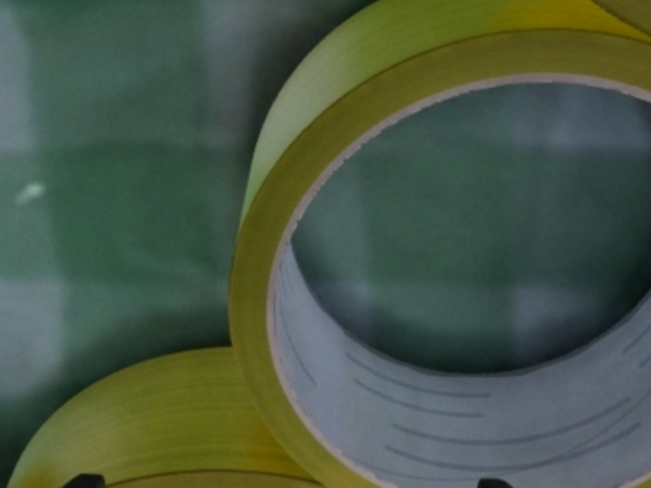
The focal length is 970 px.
| distance from camera to the point at (286, 98) | 6 in |
| the tape roll seen at (557, 450) depth | 7 in |
| distance camera to the point at (487, 60) | 5 in |
| the point at (504, 80) distance to camera | 5 in |
| lens-to-point at (91, 227) distance | 7 in |
